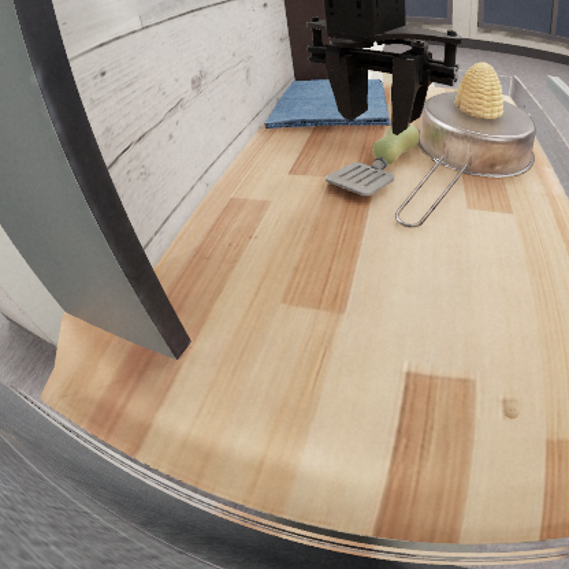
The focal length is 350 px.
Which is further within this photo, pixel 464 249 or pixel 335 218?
pixel 335 218

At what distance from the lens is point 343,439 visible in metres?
0.120

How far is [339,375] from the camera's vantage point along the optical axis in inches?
5.41

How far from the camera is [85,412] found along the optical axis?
0.137 metres

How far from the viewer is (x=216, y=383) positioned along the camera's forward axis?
0.142 m

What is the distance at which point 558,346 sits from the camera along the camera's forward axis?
12.3 centimetres

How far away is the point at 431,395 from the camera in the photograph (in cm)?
12.5

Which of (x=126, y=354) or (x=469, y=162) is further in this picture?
(x=469, y=162)

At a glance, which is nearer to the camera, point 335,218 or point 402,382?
point 402,382

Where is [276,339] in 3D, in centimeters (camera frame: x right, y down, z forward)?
(-0.3, 2.4, 15.2)

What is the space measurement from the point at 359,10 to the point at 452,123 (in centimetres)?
11.0

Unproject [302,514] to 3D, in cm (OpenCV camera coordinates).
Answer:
(0.6, 8.1, 10.4)

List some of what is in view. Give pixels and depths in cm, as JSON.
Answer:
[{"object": "yellow corn", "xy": [482, 100], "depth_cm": 19.0}, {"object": "silver metal pan", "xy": [453, 136], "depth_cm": 19.9}]

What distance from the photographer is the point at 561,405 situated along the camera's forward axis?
107 millimetres

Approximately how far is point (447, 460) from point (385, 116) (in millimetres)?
256

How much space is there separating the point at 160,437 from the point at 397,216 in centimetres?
16.1

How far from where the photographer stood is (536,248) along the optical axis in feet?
0.523

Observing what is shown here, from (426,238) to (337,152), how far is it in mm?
107
